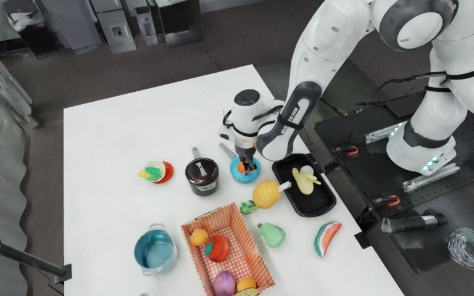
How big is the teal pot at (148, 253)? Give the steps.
Actual size: about 12.7 cm
Edge pixels: (145, 232), (165, 271)
Apparent size = sqrt((165 - 145)^2 + (271 - 232)^2) = 44 px
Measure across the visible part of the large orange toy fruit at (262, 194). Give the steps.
Actual size: about 8.2 cm
Edge pixels: (254, 188), (274, 205)
Apparent size = sqrt((274 - 254)^2 + (205 - 188)^2) = 26 px
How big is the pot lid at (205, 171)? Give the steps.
Actual size: about 11.1 cm
Edge pixels: (185, 171), (217, 171)
Apparent size = 217 - 185 = 32 px
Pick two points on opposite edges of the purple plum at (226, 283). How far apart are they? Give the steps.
Actual size: about 5.7 cm
Edge pixels: (214, 283), (235, 283)
Apparent size = 235 - 214 = 21 px
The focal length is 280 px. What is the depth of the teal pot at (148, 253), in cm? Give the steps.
Depth = focal length * actual size / apparent size = 280 * 12.7 / 44 = 80.8 cm
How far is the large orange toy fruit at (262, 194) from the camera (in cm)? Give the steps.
Depth = focal length * actual size / apparent size = 280 * 8.2 / 26 = 88.3 cm
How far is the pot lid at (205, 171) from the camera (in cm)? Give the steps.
Depth = focal length * actual size / apparent size = 280 * 11.1 / 32 = 97.1 cm
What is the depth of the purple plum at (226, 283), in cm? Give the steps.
Depth = focal length * actual size / apparent size = 280 * 5.7 / 21 = 76.0 cm
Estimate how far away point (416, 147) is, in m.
0.857
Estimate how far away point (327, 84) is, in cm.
62.4
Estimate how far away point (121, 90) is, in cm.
248.0
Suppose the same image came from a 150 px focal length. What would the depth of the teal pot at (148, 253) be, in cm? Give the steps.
Depth = focal length * actual size / apparent size = 150 * 12.7 / 44 = 43.3 cm
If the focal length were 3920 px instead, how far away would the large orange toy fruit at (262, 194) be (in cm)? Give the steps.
Depth = focal length * actual size / apparent size = 3920 * 8.2 / 26 = 1236.3 cm
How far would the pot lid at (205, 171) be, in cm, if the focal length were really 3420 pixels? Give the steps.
Depth = focal length * actual size / apparent size = 3420 * 11.1 / 32 = 1186.3 cm
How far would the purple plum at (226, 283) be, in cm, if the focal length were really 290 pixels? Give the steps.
Depth = focal length * actual size / apparent size = 290 * 5.7 / 21 = 78.7 cm
